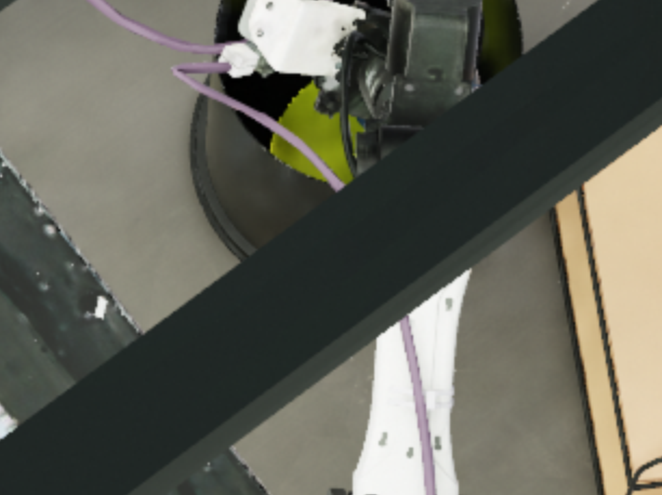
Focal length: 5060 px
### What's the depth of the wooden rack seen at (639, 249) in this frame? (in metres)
3.59

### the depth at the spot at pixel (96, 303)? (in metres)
3.73

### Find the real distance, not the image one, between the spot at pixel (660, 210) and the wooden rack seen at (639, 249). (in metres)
0.03

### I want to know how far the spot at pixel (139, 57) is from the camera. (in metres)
3.79

